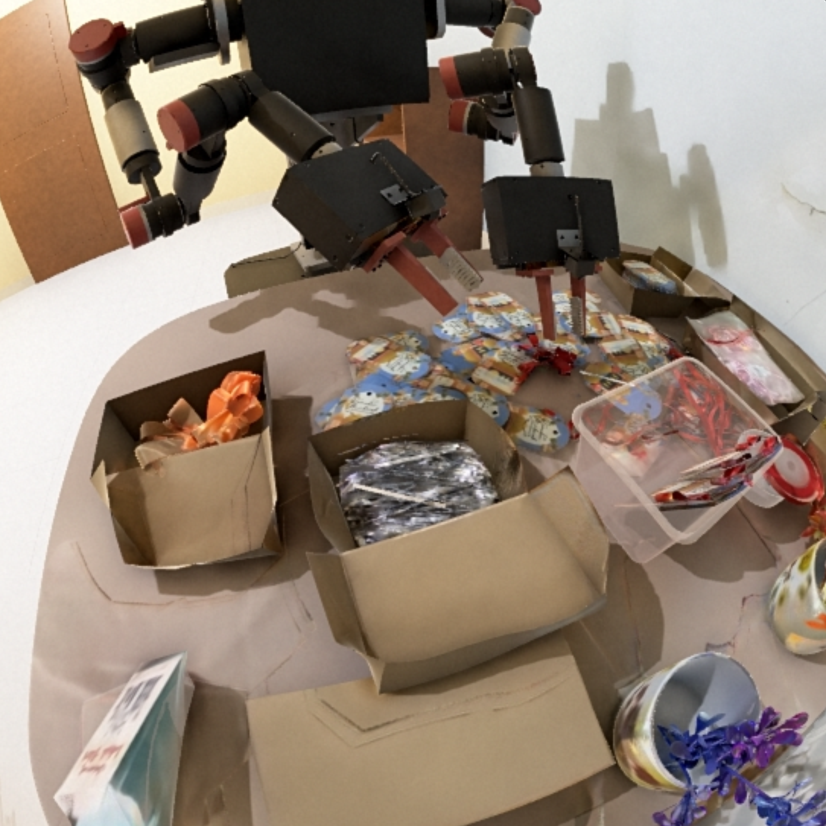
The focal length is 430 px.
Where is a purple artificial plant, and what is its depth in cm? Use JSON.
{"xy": [721, 750], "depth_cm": 13.2}
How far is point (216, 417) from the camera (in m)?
0.385
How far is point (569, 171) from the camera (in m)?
0.977
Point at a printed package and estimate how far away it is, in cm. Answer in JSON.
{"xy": [133, 729], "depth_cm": 18.5}
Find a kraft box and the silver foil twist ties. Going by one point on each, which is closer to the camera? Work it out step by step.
Kraft box: at (315, 767), depth ~ 18.0 cm
Silver foil twist ties: at (374, 516), depth ~ 35.0 cm
Comparison: 18.0 < 35.0
Closer to the camera: kraft box
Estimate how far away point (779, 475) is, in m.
0.284
